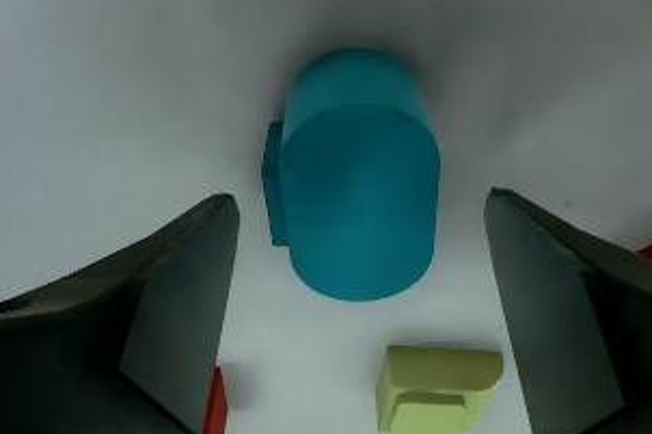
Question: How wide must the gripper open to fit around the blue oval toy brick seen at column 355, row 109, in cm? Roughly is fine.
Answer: about 4 centimetres

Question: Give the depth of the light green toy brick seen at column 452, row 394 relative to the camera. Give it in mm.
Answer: about 206 millimetres

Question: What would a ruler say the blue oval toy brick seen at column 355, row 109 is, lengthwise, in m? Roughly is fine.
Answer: about 0.07 metres

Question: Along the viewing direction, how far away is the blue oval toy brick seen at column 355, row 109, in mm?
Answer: about 119 millimetres

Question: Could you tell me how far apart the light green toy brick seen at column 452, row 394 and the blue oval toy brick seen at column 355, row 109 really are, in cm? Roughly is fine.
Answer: about 14 centimetres

